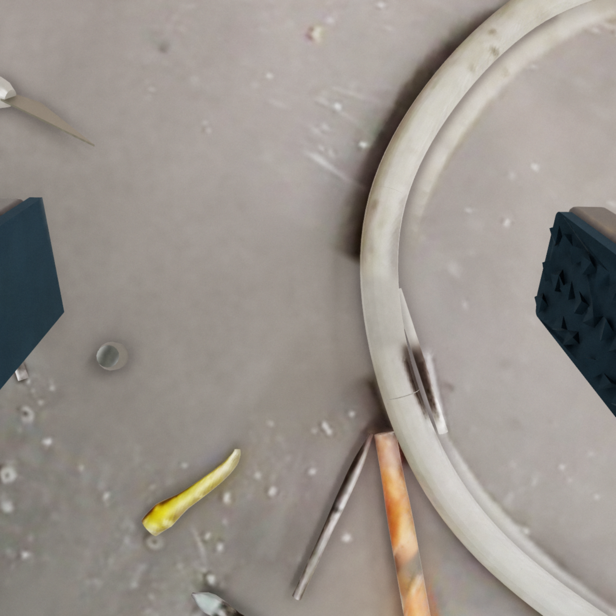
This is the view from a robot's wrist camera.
how far left-right is the small round knob relative to the hand
I need it in mm. Leave out the unit. Positive means left. 44
lateral/vertical alignment correction for the surface at (x=387, y=72)
I need it in mm. Leave out the unit. Count left and up as positive. -23, 23
Which one's nearer to the gripper jaws — the surface at (x=381, y=558) or the surface at (x=313, y=312)? surface at (x=313, y=312)
Is the gray hose seen at (x=381, y=246) on the gripper's right or left side? right
What is the distance between the camera and the small round knob? I need it in mm. Leave out the unit. 135
How much up-down offset separates the small round knob from the TCP's approach line in the tool frame? I need it in mm. Leave out the unit. Use signs: + is up. -34
Along the gripper's pointing direction, how far is the fingertip plane from the gray hose seen at (x=381, y=246)? I need it in mm. Leave out the unit. 39
